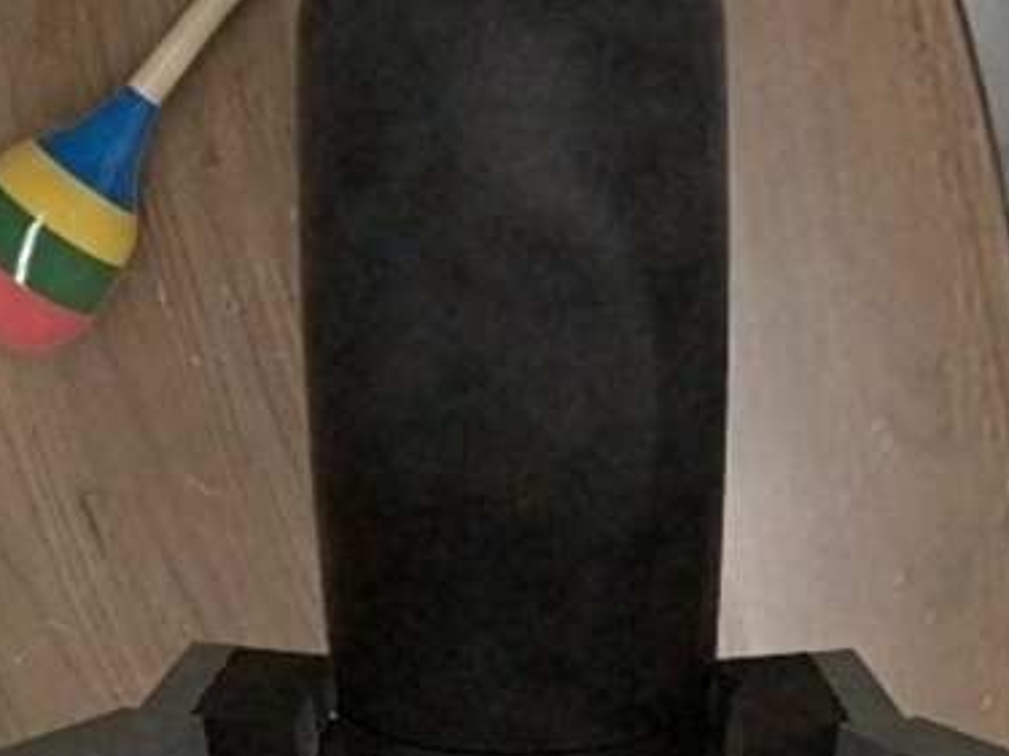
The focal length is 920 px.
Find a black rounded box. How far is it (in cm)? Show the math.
Pixel: (579, 351)
Edge pixels: (301, 324), (729, 324)
Size in the image = 729 - 301 = 428 px
Real size ≈ 3.8 cm
Depth = focal length · real size / size in the image = 920 · 3.8 / 428 = 8.2 cm
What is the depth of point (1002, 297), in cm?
29.1
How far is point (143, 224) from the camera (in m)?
0.28
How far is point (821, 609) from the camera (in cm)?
29.9
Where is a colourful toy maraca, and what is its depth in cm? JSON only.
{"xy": [63, 186], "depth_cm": 23.7}
